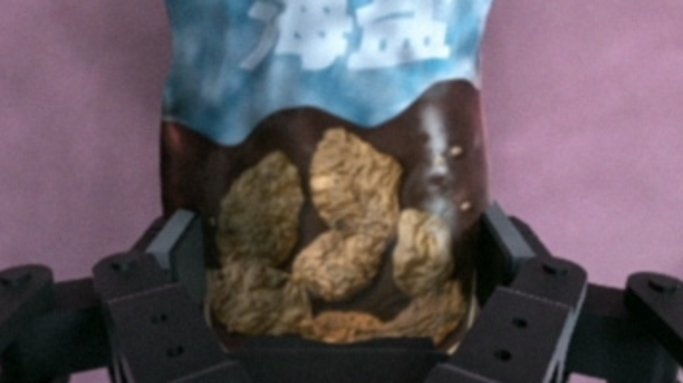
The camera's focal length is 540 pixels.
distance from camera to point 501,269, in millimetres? 119 mm.
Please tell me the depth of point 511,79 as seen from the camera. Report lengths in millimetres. It's about 174 mm away.
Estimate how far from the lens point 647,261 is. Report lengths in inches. 7.8 in.
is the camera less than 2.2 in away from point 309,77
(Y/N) N
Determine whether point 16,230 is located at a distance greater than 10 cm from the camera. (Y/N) Y
